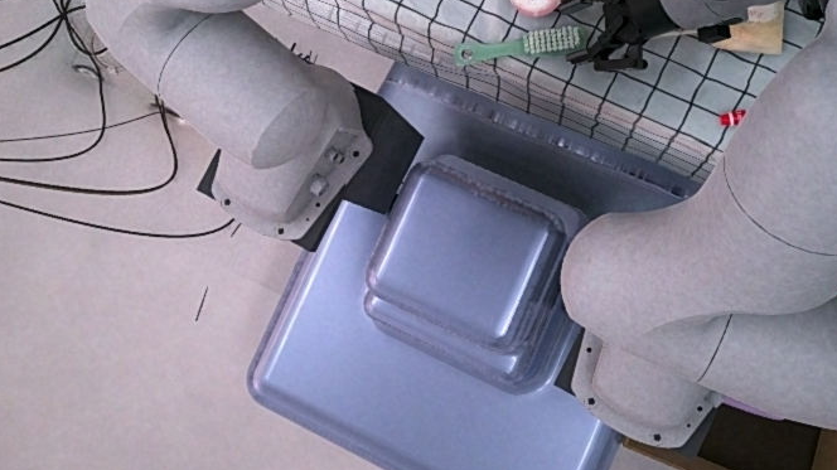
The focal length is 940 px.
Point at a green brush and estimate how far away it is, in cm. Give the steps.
Pixel: (564, 37)
Edge pixels: (454, 55), (587, 37)
Apparent size = √((587 - 454)² + (55 - 37)²) = 134 px
Real size ≈ 16.6 cm
Depth = focal length · real size / apparent size = 940 · 16.6 / 134 = 116.4 cm
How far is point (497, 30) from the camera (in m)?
1.178
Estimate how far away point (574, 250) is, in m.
0.752
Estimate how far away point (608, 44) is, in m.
1.079
